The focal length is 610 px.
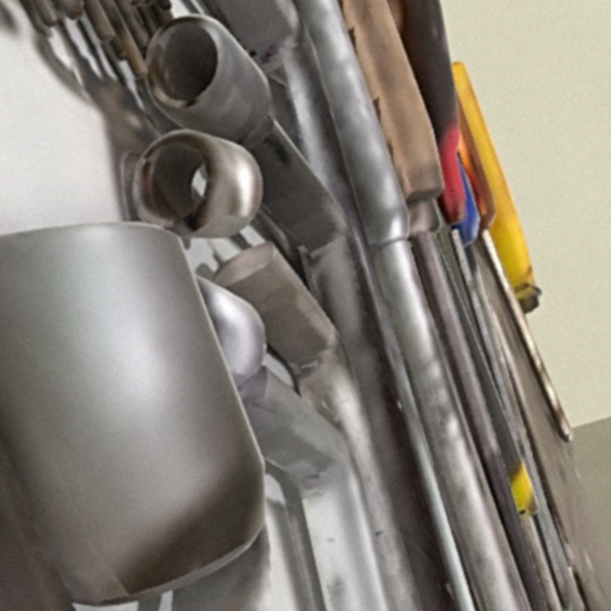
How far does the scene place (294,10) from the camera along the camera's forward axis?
123 mm

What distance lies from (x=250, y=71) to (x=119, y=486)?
0.07m

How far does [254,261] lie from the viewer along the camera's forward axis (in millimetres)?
79

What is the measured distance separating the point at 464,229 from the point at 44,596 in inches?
6.96

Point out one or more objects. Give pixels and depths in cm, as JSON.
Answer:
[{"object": "grey metal cylinder", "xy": [53, 344], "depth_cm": 3.9}]

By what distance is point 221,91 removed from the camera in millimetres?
85

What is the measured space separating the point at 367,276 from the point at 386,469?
0.106ft

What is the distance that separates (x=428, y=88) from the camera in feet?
0.55

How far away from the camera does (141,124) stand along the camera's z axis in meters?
0.09

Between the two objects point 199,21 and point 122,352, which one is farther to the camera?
point 199,21

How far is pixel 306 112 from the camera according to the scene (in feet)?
0.40

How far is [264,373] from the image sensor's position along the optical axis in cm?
6.8

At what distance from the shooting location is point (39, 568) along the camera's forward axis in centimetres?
3.6

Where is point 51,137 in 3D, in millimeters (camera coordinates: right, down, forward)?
(-27, -18, 72)

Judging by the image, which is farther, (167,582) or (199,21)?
(199,21)

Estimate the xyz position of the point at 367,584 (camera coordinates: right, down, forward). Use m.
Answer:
(0.008, 0.036, 0.073)

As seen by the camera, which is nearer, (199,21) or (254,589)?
(254,589)
